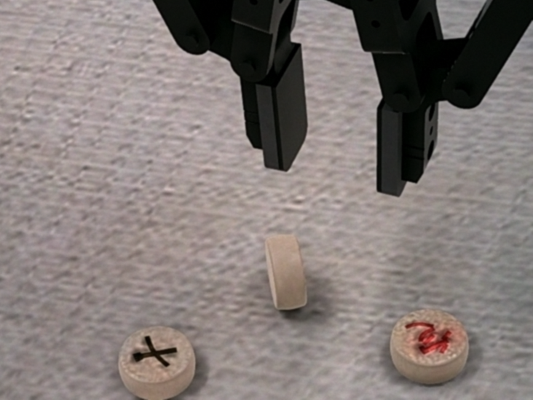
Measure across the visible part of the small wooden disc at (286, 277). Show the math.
Real span ≈ 2.5 cm
Endpoints: (280, 234), (291, 308)
Span in the image = √((291 − 280)² + (308 − 234)²) = 75 px
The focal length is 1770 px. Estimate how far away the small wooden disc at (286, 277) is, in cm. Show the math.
Depth = focal length × real span / span in the image = 1770 × 2.5 / 75 = 59.0 cm
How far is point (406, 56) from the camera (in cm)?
50.2
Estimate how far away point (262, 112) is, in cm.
54.2
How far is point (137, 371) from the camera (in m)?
0.577
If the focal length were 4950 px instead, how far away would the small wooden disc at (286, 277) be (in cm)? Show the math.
Depth = focal length × real span / span in the image = 4950 × 2.5 / 75 = 165.0 cm
